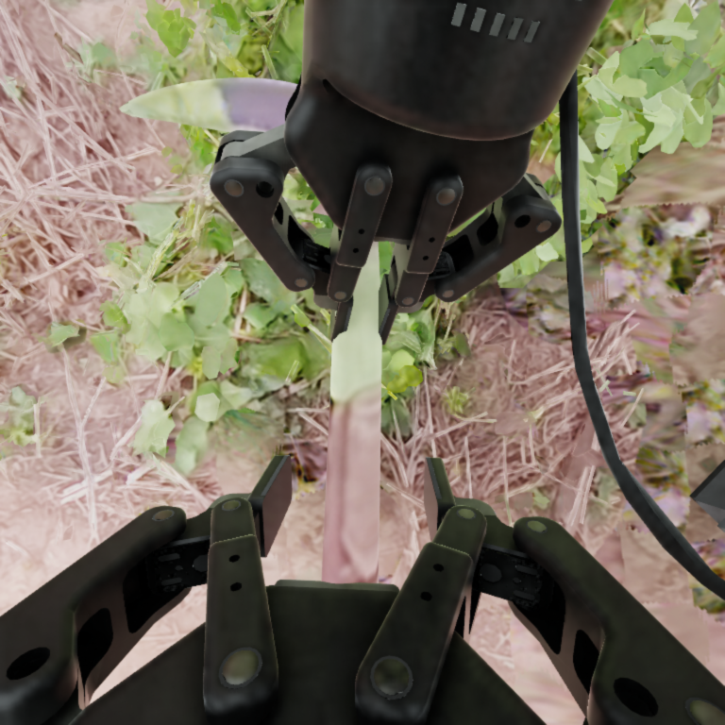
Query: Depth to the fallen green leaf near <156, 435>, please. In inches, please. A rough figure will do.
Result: Approximately 19 inches.
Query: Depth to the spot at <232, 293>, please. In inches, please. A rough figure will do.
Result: Approximately 20 inches.
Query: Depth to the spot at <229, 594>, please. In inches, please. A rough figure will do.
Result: Approximately 3 inches.
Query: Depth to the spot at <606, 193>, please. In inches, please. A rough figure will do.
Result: Approximately 20 inches.
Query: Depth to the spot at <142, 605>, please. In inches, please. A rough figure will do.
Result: Approximately 4 inches.
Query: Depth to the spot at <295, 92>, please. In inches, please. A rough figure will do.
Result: Approximately 5 inches.
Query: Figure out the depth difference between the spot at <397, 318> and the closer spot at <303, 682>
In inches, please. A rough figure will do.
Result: Approximately 16 inches.
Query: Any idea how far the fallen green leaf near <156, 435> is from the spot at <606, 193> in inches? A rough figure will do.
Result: Approximately 27 inches.
